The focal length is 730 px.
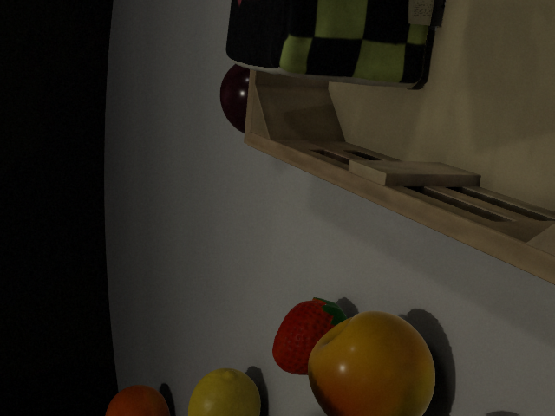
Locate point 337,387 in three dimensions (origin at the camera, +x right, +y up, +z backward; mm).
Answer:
(27, -81, -330)

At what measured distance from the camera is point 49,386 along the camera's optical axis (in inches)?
51.78

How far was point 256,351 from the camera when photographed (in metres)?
0.56

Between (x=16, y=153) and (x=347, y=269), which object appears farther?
(x=16, y=153)

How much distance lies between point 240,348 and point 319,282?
0.15m

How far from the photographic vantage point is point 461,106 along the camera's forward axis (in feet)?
1.08

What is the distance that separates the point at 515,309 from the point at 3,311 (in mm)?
1107

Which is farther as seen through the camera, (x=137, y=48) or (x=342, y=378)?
(x=137, y=48)

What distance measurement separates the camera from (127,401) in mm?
753

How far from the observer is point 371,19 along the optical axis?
332 mm

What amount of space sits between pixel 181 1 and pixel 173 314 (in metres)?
0.33

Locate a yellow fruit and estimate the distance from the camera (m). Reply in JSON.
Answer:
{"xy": [384, 373], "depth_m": 0.324}

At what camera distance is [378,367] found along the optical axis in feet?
1.06

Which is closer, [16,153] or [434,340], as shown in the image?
[434,340]

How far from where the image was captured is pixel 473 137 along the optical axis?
1.060 ft

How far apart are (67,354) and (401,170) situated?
44.38 inches

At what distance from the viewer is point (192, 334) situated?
2.343 ft

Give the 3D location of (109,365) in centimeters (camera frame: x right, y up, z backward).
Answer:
(-31.1, -29.2, -135.2)
